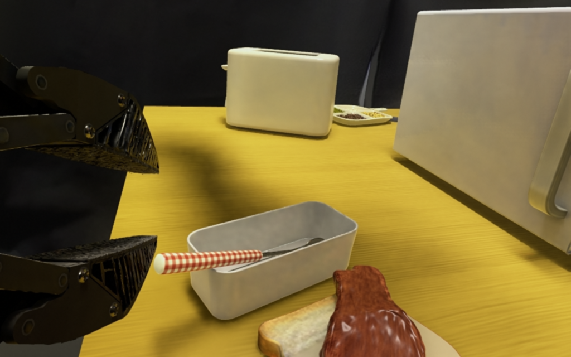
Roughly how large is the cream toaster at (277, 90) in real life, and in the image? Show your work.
Real size: about 22.5 cm
Endpoints: (226, 85), (335, 97)
Size in pixels = sqrt((335 - 226)^2 + (97 - 85)^2) = 110 px
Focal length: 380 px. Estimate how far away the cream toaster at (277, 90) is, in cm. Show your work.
Distance from the camera = focal length * real size / size in pixels = 380 * 22.5 / 110 = 77.7 cm
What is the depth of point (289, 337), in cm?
26.1
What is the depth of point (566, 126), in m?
0.348
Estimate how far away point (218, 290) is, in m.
0.278
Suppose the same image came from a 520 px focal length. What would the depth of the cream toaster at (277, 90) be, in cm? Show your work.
Distance from the camera = focal length * real size / size in pixels = 520 * 22.5 / 110 = 106.4 cm
